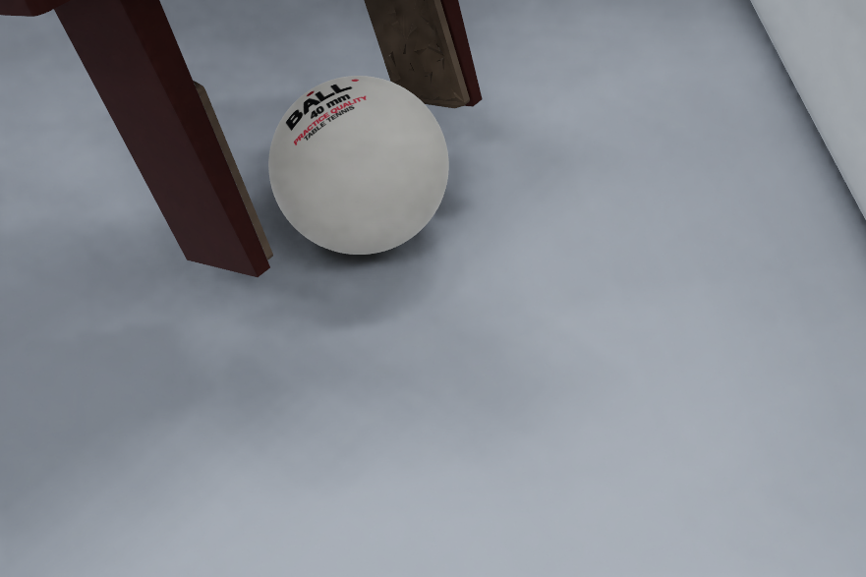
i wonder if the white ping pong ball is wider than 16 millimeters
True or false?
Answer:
True.
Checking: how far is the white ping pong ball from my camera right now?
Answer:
249 millimeters.
